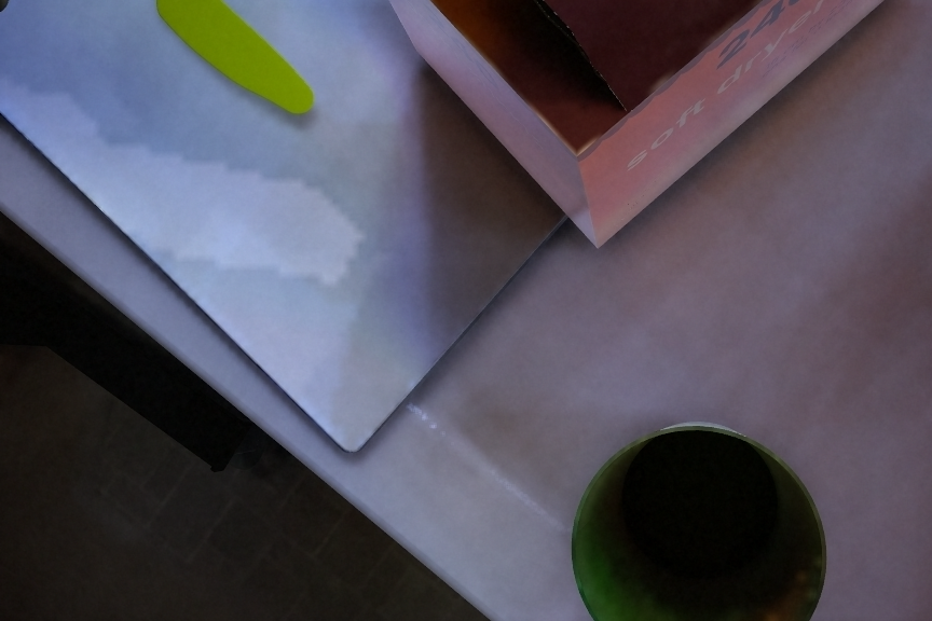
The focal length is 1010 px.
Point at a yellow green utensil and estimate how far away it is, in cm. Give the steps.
Pixel: (236, 43)
Opposite edges: (219, 70), (255, 30)
Size in the image = sqrt((255 - 219)^2 + (70 - 30)^2) = 54 px
Physical size: about 2.2 cm
Distance from the camera = focal length * physical size / size in the image = 1010 * 2.2 / 54 = 41.1 cm
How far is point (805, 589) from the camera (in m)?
0.289
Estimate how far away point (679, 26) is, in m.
0.250
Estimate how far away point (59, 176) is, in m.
0.417
